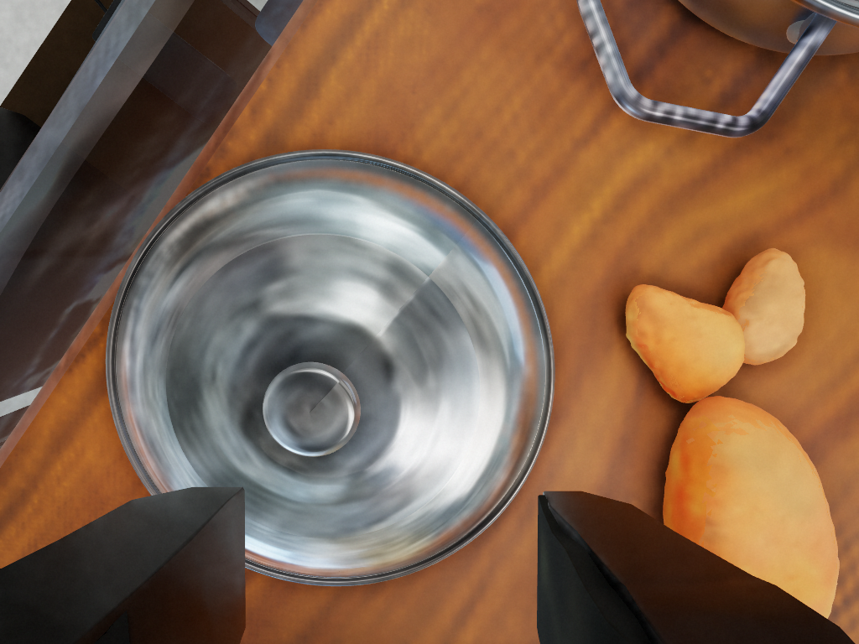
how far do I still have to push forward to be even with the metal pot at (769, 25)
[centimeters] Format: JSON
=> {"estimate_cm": 2.5}
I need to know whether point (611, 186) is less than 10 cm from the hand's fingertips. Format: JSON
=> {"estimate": true}
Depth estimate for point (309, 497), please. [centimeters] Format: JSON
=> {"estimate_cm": 10.2}
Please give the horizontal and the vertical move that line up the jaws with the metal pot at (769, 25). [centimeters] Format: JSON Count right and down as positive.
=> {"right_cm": 6.6, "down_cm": -8.6}
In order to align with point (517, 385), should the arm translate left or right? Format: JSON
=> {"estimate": "right"}
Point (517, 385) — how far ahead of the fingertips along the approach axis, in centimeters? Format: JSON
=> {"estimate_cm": 2.9}
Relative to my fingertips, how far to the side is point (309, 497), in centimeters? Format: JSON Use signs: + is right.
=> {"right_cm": -1.8}
